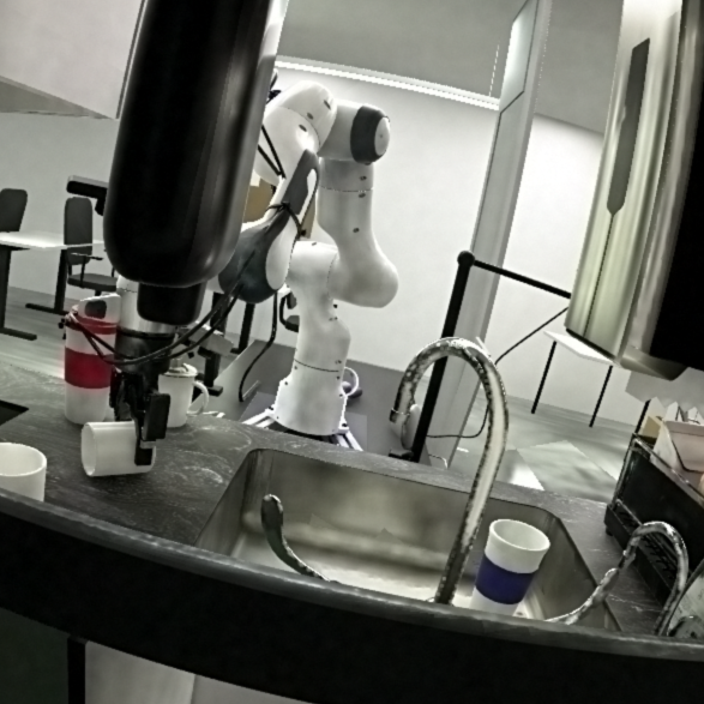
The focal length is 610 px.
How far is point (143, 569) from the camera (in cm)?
45.1
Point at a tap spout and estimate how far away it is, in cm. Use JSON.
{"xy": [443, 595], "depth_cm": 51.7}
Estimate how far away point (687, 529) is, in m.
0.65
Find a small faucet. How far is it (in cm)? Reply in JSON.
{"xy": [669, 531], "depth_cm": 53.0}
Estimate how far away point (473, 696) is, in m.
0.44
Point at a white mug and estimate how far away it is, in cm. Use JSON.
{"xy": [115, 449], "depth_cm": 74.9}
